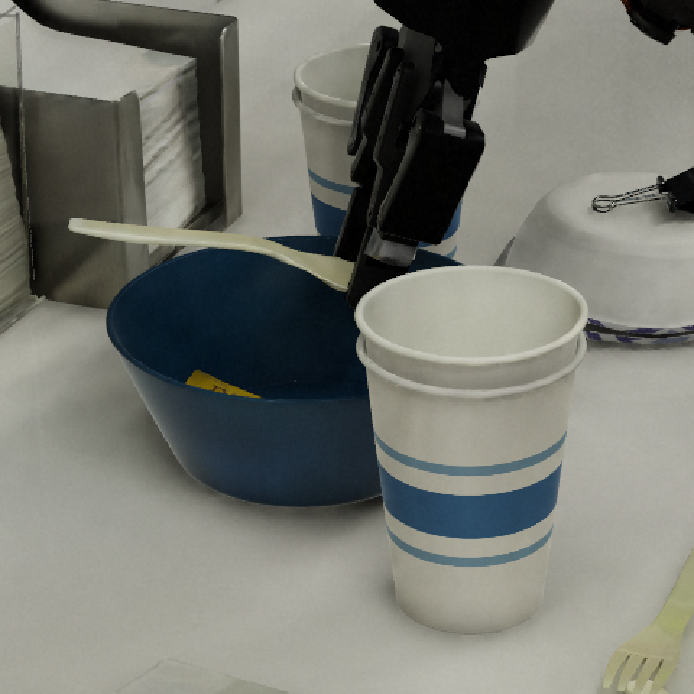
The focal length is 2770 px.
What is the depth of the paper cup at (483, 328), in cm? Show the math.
True size ≈ 8.5 cm
Endpoints: (358, 328), (584, 328)
Size in pixels = 584 − 358 = 226 px
Depth = focal length × true size / size in pixels = 2770 × 8.5 / 226 = 104.2 cm
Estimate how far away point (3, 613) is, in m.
1.11
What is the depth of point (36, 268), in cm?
138.3
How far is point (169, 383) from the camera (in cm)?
115.2
